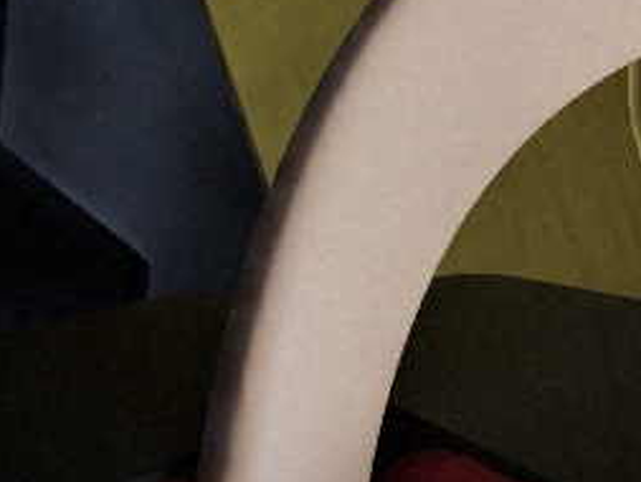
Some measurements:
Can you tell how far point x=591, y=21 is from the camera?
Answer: The camera is 13 cm from point x=591, y=21.
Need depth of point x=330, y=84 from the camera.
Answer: I'd estimate 11 cm.
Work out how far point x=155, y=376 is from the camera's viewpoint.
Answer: Looks like 13 cm.
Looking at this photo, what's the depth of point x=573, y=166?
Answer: Somewhere near 32 cm.
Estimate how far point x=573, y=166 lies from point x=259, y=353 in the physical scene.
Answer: They're about 22 cm apart.
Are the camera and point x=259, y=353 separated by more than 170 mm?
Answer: Nope.
